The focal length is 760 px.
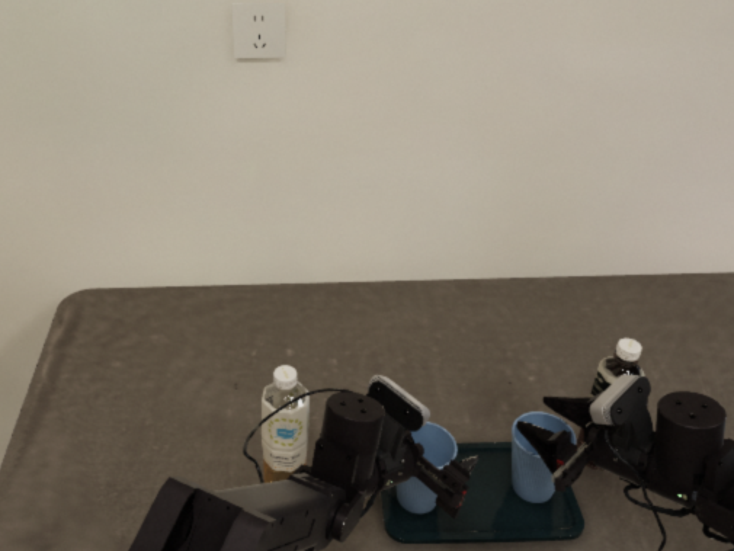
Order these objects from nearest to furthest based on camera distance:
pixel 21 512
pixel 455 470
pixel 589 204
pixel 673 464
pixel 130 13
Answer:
pixel 673 464, pixel 455 470, pixel 21 512, pixel 130 13, pixel 589 204

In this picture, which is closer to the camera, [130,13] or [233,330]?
[130,13]

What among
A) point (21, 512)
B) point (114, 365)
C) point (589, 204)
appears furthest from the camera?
point (589, 204)

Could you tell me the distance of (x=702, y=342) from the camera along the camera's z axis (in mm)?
1398

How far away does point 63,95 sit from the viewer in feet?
3.941

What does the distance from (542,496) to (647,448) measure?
0.268m

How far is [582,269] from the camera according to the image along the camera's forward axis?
1.536m

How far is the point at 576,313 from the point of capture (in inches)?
56.87

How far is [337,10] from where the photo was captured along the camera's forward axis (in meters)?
1.179

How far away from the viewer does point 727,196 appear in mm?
1475

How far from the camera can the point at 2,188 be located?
128.4 cm

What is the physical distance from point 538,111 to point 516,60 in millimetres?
105

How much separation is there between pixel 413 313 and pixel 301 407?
0.477 m

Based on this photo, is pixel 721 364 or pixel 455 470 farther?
pixel 721 364

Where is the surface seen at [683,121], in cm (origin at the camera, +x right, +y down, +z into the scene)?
(55.2, -27.1, 137.0)

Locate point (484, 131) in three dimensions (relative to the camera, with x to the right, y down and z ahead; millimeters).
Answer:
(204, -251, 1334)

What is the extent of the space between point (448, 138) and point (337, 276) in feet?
1.130

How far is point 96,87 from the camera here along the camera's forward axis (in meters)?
1.201

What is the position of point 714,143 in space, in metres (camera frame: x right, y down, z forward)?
(0.617, -0.238, 1.403)

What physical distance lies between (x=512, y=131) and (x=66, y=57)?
760 millimetres

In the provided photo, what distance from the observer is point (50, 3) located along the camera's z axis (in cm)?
111.5

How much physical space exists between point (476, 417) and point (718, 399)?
0.399 metres

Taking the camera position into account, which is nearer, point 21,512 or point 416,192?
point 21,512
